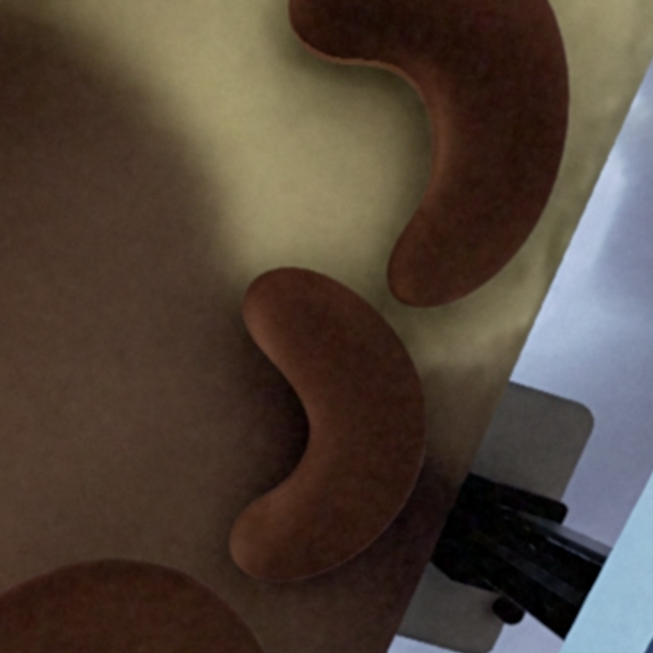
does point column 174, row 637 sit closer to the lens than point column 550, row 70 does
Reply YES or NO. YES
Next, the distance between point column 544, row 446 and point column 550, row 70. About 753 mm
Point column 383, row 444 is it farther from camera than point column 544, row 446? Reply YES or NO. NO
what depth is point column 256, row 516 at About 132 mm
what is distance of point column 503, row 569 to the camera About 605 mm
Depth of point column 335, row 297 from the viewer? About 142 mm
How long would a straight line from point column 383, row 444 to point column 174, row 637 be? About 81 mm
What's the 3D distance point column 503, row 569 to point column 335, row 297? About 612 mm
